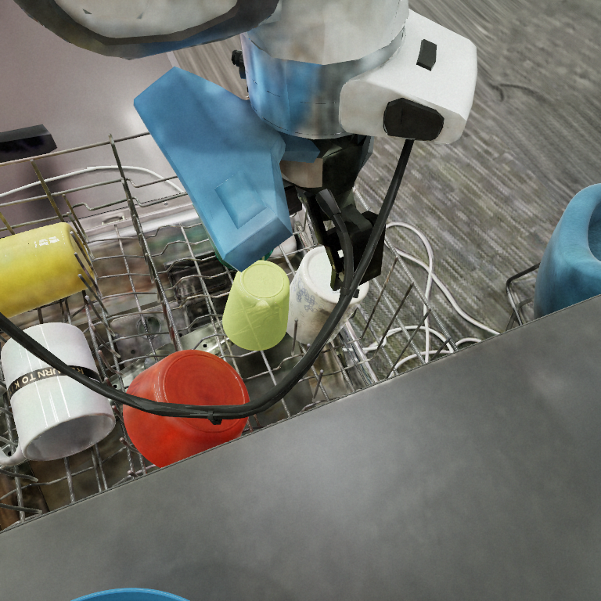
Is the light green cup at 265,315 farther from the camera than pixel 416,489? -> yes
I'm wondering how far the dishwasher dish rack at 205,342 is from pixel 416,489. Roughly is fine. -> roughly 40 cm
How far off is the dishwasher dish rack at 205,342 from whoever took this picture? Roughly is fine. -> Maybe 59 cm.
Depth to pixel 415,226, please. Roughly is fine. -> Looks like 148 cm.
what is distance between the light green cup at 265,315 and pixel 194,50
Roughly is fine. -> roughly 179 cm
